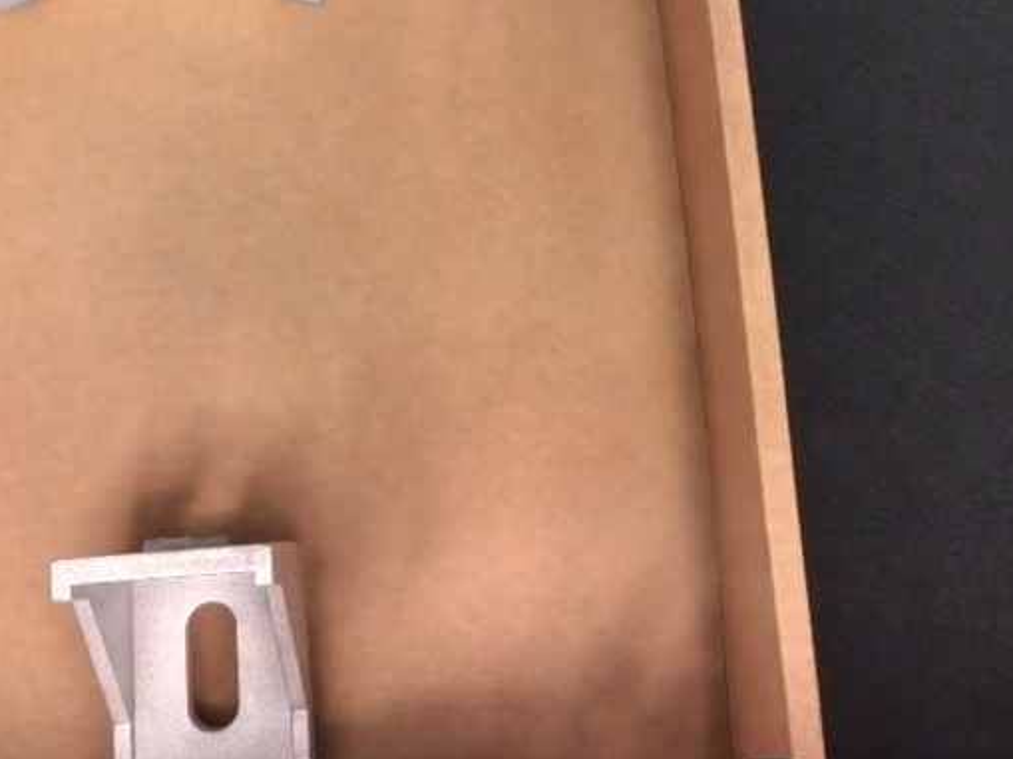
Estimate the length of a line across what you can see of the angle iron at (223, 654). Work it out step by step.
Real span ≈ 3.6 cm
Edge pixels: (93, 663), (308, 649)
Span in the image = sqrt((308 - 93)^2 + (663 - 649)^2) = 215 px
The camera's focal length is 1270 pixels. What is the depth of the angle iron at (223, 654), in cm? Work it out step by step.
Depth = focal length * real span / span in the image = 1270 * 3.6 / 215 = 21.3 cm
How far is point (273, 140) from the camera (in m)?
0.26
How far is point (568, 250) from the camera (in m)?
0.25
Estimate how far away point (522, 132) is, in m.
0.26
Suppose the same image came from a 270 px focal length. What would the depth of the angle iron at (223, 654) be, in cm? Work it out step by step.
Depth = focal length * real span / span in the image = 270 * 3.6 / 215 = 4.5 cm
